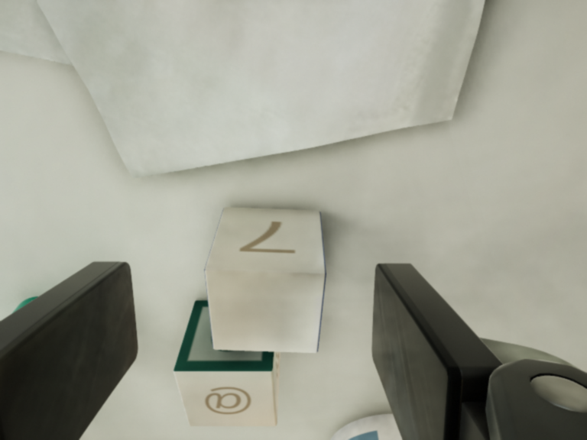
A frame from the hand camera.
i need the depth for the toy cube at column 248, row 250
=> 10.2 cm
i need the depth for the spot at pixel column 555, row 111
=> 10.4 cm
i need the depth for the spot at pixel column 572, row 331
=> 15.0 cm
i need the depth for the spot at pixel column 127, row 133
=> 10.4 cm
